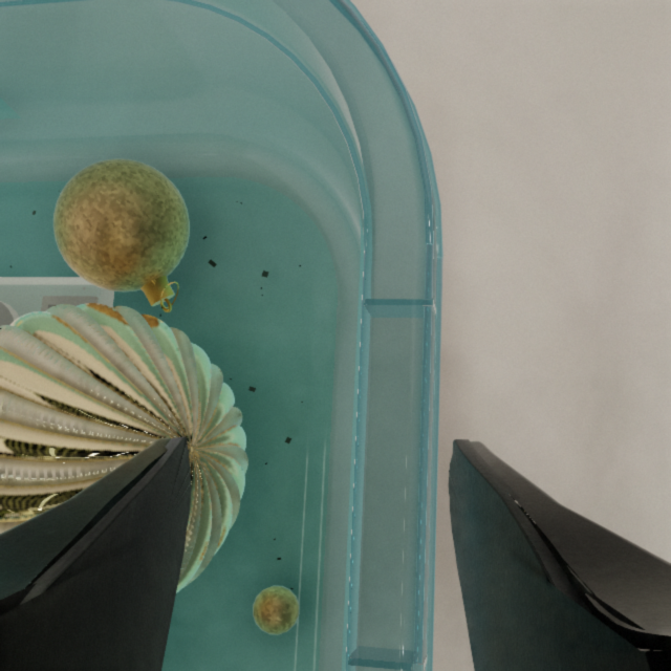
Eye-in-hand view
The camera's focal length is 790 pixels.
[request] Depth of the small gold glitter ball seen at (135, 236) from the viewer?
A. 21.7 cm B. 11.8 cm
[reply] A.
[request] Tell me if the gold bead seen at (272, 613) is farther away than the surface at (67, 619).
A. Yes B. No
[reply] A.
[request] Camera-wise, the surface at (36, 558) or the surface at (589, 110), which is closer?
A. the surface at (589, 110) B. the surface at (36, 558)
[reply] B.
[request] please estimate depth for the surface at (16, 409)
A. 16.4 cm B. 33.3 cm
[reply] A.
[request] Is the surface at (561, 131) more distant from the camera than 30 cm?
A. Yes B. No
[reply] B.
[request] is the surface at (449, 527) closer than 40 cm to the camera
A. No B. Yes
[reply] B.
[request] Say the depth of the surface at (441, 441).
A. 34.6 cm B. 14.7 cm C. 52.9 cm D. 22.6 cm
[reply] D.
